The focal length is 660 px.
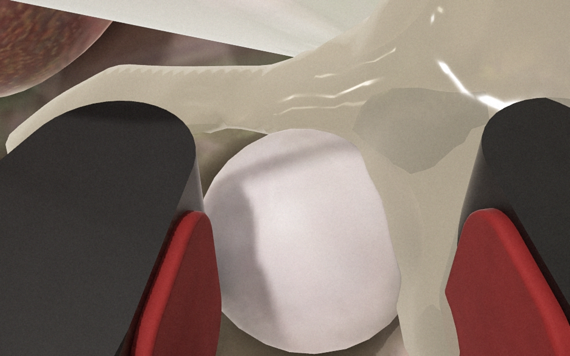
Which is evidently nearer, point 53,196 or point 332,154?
point 53,196

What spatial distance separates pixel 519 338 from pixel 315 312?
0.04m

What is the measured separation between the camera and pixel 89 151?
92 mm

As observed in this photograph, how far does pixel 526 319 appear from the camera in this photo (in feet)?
0.26

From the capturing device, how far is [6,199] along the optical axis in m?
0.09

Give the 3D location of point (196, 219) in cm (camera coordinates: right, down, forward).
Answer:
(-1.2, 0.5, 8.7)

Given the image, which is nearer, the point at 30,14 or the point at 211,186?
the point at 211,186

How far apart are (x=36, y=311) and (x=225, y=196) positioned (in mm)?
50

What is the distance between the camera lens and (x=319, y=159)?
4.60 inches

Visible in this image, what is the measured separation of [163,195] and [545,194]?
0.05m

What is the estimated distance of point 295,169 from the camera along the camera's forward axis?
0.378 ft

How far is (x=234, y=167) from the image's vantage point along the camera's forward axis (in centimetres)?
12.3

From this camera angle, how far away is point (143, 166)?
0.09 metres

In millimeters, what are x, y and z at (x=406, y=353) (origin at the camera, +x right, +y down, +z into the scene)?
(22, 32, 119)

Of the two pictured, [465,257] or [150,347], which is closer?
[150,347]

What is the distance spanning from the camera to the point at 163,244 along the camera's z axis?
0.08 meters

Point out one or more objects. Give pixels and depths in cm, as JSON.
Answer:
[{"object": "egg", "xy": [313, 288], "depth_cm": 11.1}]
